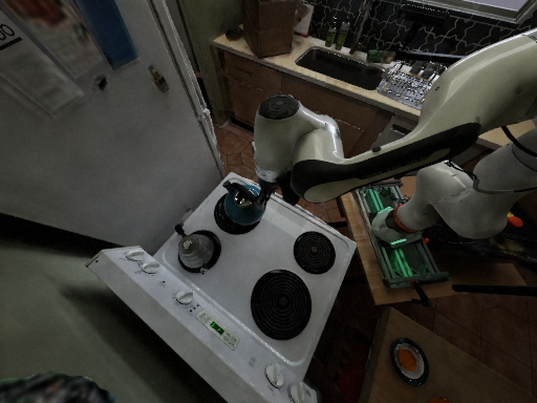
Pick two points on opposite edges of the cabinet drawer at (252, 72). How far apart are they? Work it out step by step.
Physical span ≈ 22.0 cm
Opposite edges: (248, 83), (256, 62)
Span in the image = √((256 - 248)² + (83 - 62)²) = 22 px
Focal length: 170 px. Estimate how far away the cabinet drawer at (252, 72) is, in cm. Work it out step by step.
Depth = focal length × physical span / span in the image = 170 × 22.0 / 22 = 170.0 cm
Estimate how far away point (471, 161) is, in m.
1.226
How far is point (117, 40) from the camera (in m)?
0.479
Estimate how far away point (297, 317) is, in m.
0.678
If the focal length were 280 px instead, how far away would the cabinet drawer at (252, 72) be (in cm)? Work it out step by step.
Depth = focal length × physical span / span in the image = 280 × 22.0 / 22 = 280.0 cm
